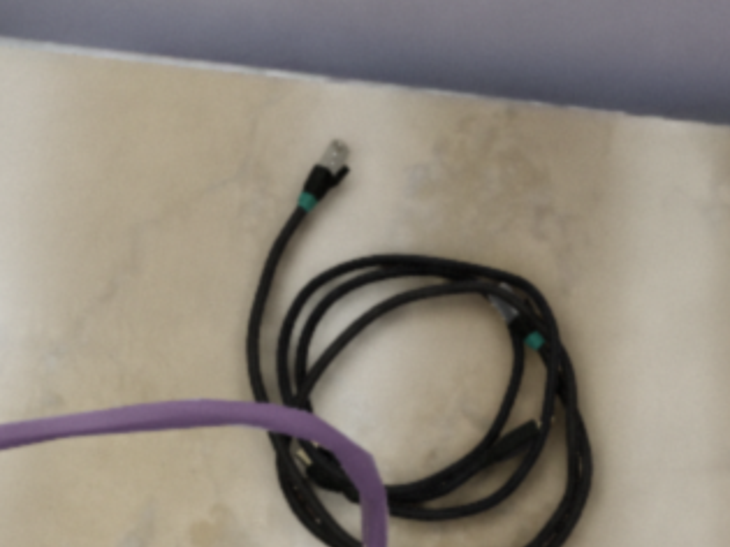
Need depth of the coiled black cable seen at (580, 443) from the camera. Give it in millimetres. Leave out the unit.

629

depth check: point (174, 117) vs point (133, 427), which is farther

point (174, 117)

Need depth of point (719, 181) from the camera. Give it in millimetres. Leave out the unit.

700

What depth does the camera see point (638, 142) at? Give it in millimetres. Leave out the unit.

711

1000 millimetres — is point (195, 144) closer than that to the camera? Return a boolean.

True

